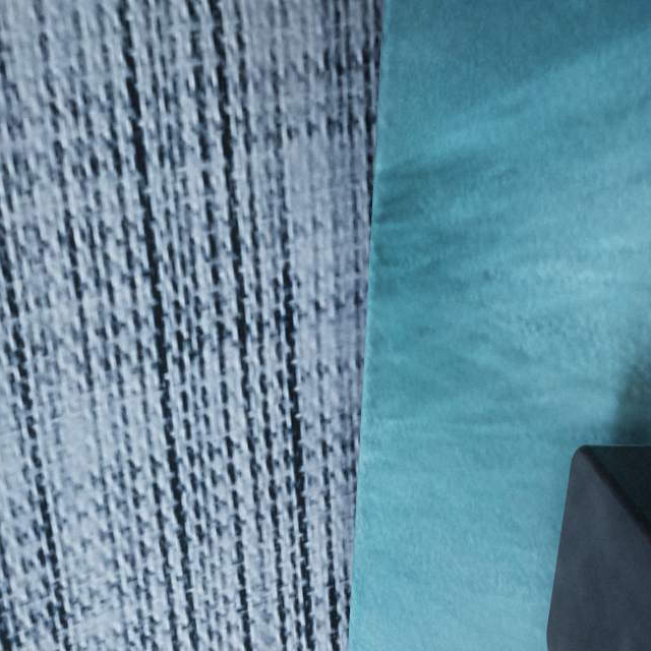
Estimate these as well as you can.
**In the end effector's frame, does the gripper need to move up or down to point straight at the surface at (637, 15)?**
up

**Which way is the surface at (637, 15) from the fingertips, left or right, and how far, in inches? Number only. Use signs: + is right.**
1.2

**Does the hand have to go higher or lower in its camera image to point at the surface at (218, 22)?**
up

